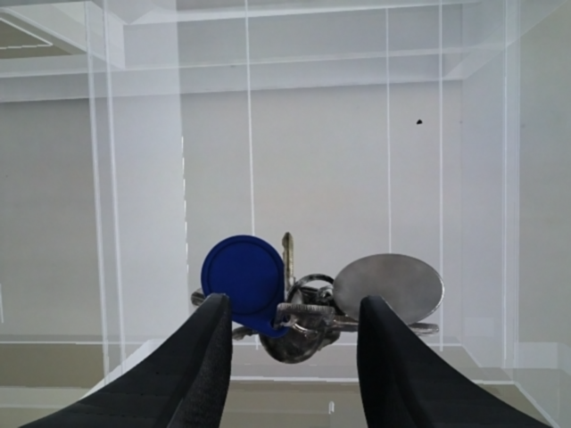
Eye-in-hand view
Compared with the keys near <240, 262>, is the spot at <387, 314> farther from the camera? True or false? False
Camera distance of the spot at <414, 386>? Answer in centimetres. Around 7.9 cm
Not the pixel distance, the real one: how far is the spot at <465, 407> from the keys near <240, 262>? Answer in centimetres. Around 11.0 cm
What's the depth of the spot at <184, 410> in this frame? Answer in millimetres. Around 75 mm
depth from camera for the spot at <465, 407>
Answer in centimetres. Around 7.2 cm
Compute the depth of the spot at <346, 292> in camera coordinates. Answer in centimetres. Around 16.3 cm
